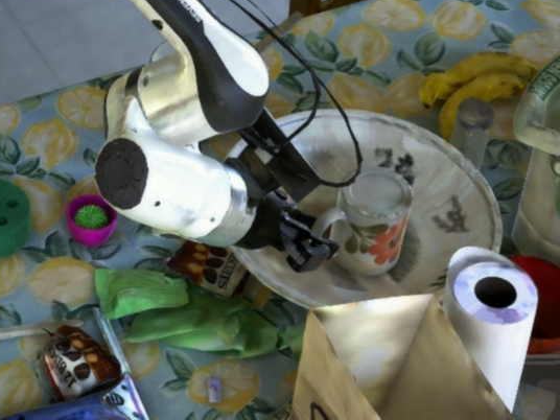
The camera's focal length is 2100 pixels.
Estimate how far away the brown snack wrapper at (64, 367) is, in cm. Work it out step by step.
True size ≈ 7.6 cm
Edge pixels: (44, 388), (94, 339)
Size in the image = √((94 − 44)² + (388 − 339)²) = 70 px
Distance from the camera = focal length × true size / size in the image = 2100 × 7.6 / 70 = 228.0 cm
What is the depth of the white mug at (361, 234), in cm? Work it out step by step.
True size ≈ 12.7 cm
Edge pixels: (338, 265), (404, 177)
Size in the image = √((404 − 338)² + (265 − 177)²) = 110 px
Distance from the camera = focal length × true size / size in the image = 2100 × 12.7 / 110 = 242.5 cm
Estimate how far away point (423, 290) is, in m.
2.392
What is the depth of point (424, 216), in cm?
248.0
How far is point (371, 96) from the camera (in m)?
2.648
